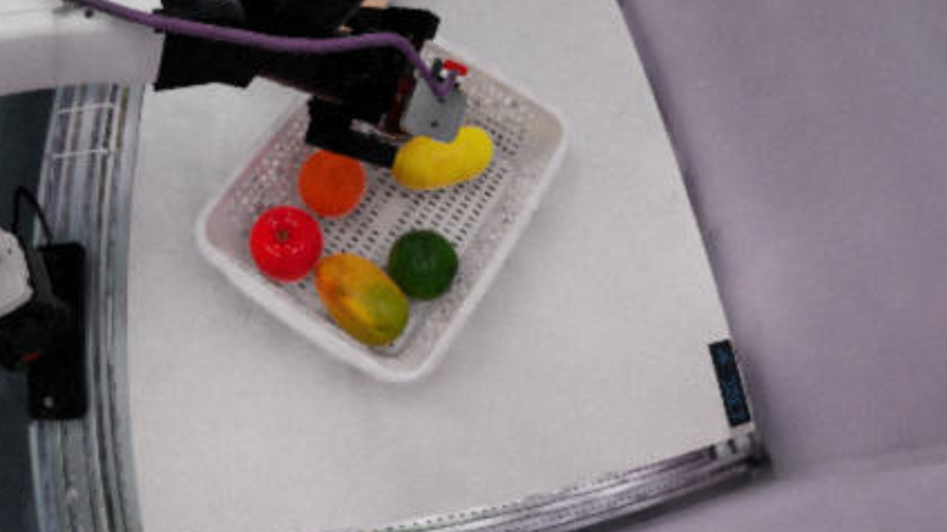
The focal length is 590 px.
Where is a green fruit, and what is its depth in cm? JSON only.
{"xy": [407, 262], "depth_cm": 57.1}
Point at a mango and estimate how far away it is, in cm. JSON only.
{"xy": [356, 278], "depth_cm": 55.3}
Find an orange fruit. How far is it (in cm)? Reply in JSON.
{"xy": [340, 175], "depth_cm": 58.7}
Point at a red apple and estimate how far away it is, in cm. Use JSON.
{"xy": [298, 233], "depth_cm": 55.2}
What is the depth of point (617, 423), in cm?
62.3
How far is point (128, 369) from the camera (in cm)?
51.7
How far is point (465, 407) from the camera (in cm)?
59.4
